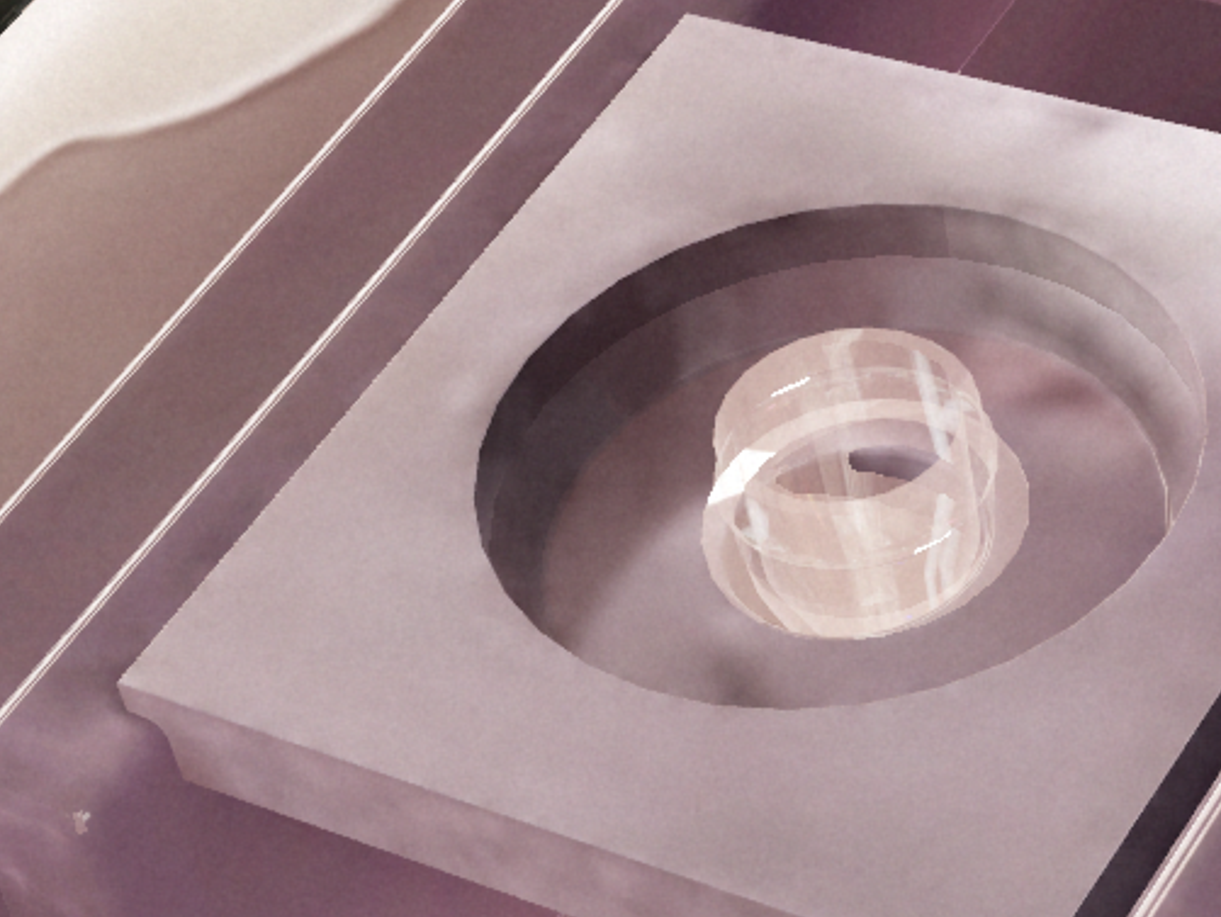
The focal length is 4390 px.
Q1. Hey, how wide's the clear preform seen at [908, 543]?
A1. 3.0 cm.

Q2. How far does the camera sit from the clear preform seen at [908, 543]?
A2. 40.4 cm.

